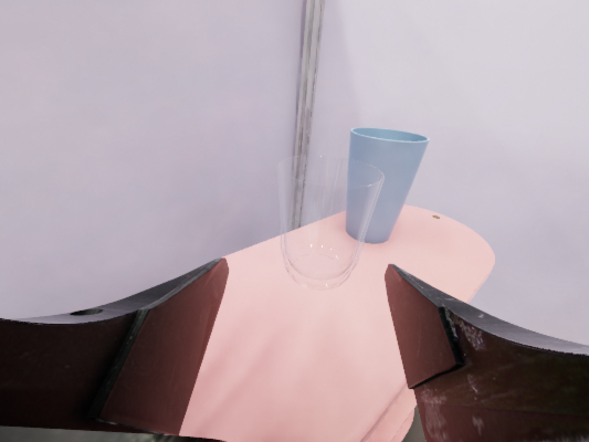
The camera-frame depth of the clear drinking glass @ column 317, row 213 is 18 centimetres.
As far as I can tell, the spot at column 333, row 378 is 16 centimetres from the camera.
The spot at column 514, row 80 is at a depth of 45 centimetres.
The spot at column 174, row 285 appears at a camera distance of 10 centimetres.
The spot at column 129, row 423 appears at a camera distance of 7 centimetres.
